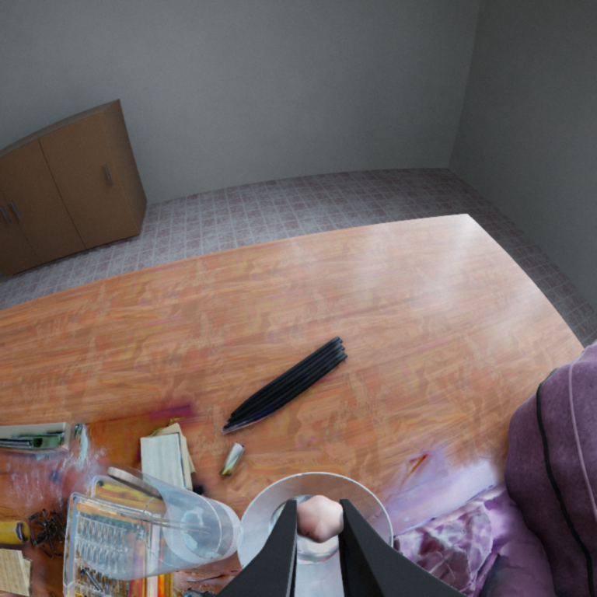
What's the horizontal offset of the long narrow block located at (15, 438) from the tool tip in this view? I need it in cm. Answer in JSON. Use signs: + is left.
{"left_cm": 34.1}
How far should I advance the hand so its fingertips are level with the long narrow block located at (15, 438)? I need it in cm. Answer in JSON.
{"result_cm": 11.2}
